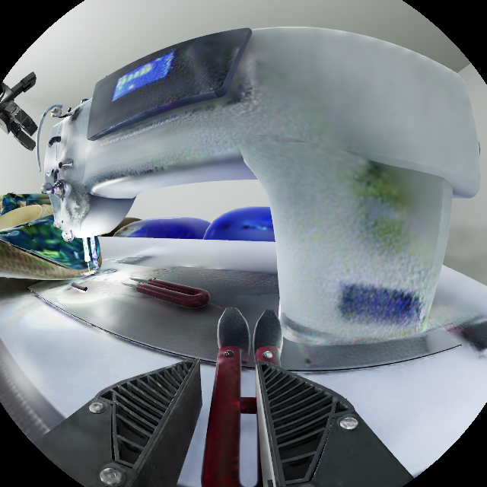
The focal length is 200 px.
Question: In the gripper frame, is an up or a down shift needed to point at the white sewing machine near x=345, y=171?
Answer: up

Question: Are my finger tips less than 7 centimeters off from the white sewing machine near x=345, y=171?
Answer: no

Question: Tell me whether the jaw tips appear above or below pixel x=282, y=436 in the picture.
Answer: above

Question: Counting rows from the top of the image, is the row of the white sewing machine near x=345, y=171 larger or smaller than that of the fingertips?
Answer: smaller

